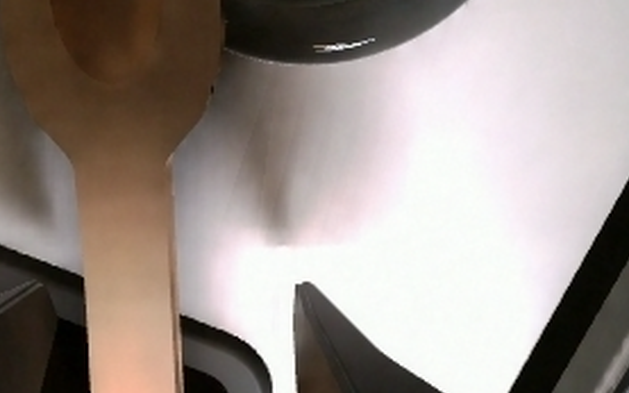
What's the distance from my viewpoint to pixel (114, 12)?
4.1 in

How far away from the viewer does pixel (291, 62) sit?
4.5 in

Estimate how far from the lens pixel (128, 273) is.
4.5 in

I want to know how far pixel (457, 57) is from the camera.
4.7 in

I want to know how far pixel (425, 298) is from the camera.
5.3 in

